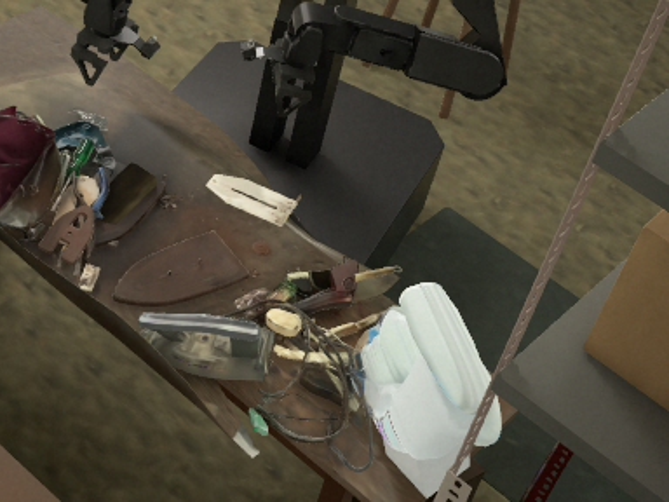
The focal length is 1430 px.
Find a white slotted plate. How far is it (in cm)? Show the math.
Pixel: (230, 196)
Edges: (205, 185), (292, 211)
Apparent size = √((292 − 205)² + (211 − 185)²) = 91 px
Real size ≈ 17.0 cm
Depth = focal length × real size ÷ apparent size = 1430 × 17.0 ÷ 91 = 267.1 cm
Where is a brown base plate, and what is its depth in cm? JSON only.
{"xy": [147, 203], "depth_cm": 261.9}
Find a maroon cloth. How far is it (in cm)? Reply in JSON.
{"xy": [7, 157], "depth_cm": 251.0}
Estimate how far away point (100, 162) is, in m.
2.674
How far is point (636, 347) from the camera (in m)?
1.802
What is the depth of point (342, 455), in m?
2.246
